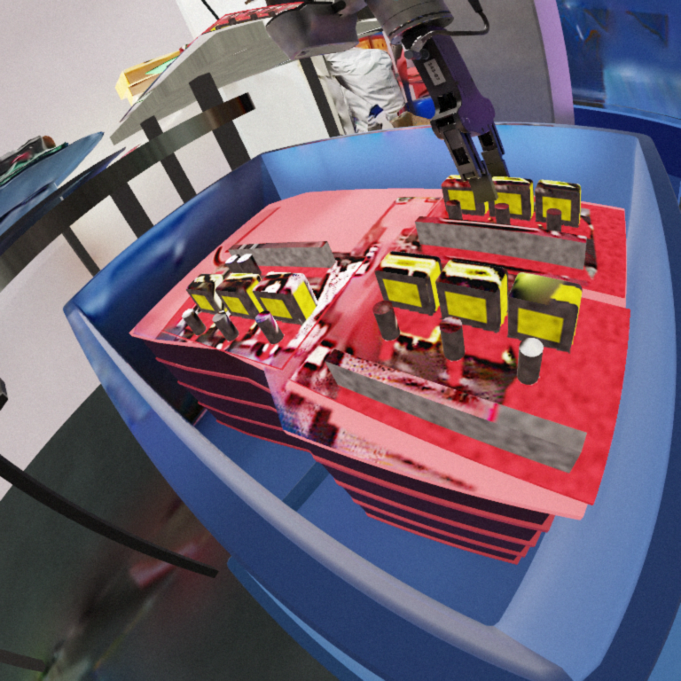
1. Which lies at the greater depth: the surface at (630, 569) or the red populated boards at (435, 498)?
The red populated boards at (435, 498).
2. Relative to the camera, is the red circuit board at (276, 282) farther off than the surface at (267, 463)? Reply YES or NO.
NO.
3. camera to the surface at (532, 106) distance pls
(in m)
Approximately 0.343 m.
